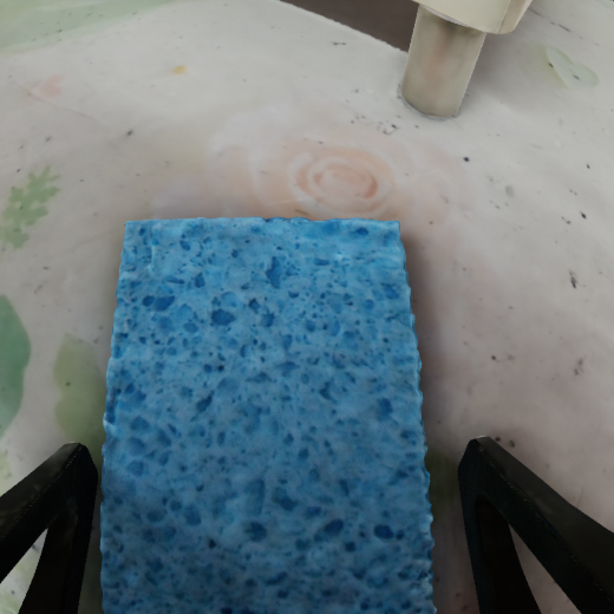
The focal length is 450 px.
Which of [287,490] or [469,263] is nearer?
[287,490]

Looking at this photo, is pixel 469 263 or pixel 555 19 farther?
pixel 555 19

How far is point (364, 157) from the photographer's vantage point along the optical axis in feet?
0.492

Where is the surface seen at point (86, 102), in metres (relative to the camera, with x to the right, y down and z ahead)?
(-0.089, -0.082, 0.155)

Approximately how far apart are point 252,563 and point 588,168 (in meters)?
0.186

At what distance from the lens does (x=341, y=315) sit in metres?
0.110

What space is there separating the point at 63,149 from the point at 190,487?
0.426 ft

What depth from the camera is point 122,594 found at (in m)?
0.082

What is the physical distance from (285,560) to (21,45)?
24.9 cm

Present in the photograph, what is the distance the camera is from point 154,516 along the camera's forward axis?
0.090 m

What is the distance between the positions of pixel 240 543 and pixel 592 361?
0.388 feet

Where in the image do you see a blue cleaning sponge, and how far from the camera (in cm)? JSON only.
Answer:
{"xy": [268, 496], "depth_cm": 9.4}

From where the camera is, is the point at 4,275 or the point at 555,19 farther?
the point at 555,19

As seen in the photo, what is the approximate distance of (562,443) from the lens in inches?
4.61

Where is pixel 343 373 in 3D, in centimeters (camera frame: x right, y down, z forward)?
(0.8, 1.6, 10.5)

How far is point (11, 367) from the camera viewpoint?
11.4cm

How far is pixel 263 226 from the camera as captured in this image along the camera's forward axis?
11.7 cm

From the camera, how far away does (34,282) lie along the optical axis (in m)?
0.125
